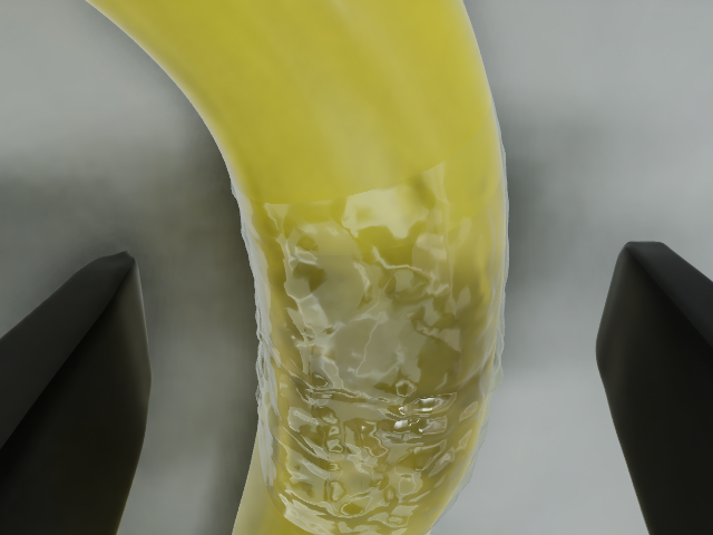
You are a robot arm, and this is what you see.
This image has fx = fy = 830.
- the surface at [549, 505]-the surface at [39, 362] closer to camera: surface at [39, 362]
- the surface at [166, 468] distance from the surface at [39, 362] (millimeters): 76
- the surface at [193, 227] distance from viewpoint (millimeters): 129
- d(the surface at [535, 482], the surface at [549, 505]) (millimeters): 11
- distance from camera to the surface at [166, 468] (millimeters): 157
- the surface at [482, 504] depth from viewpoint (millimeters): 186
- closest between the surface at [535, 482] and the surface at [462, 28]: surface at [462, 28]
